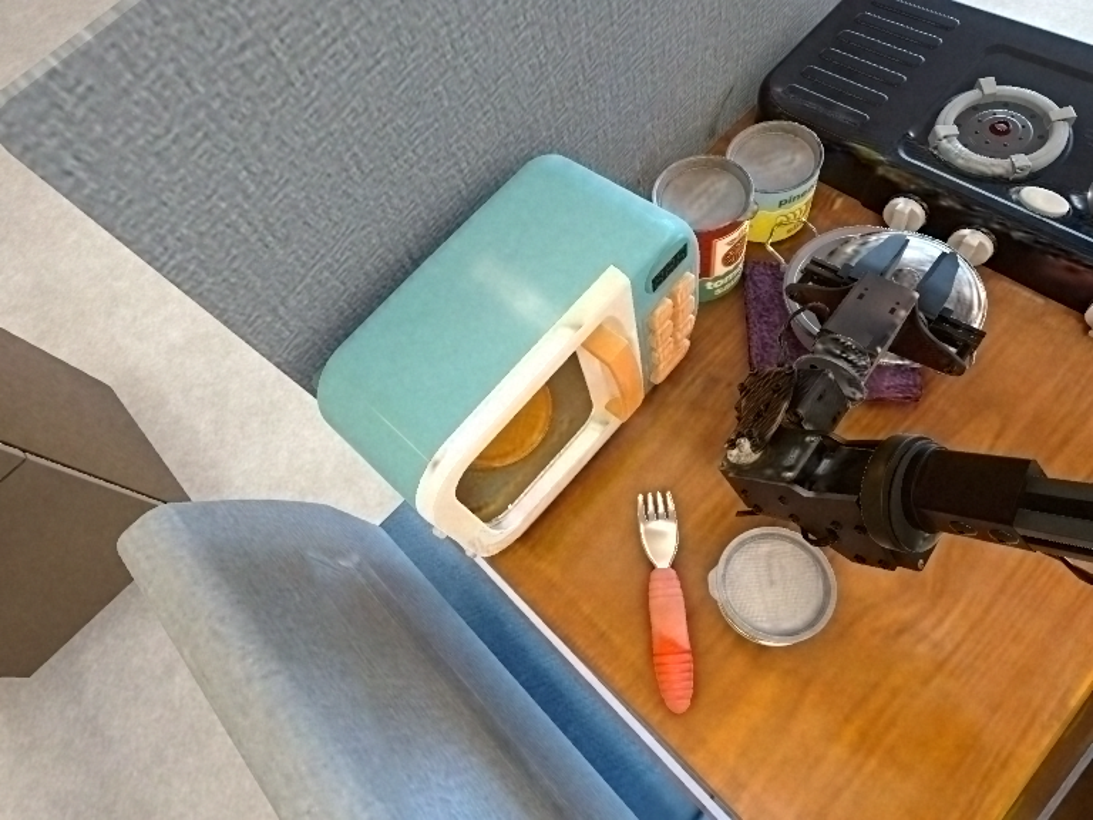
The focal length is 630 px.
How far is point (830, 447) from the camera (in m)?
0.289
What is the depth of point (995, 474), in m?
0.221
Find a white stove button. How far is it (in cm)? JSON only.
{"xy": [1048, 204], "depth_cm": 40.8}
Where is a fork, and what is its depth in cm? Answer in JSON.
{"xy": [676, 658], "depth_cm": 36.5}
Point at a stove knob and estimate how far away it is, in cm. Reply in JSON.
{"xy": [910, 215], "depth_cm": 44.9}
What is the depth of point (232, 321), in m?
0.310
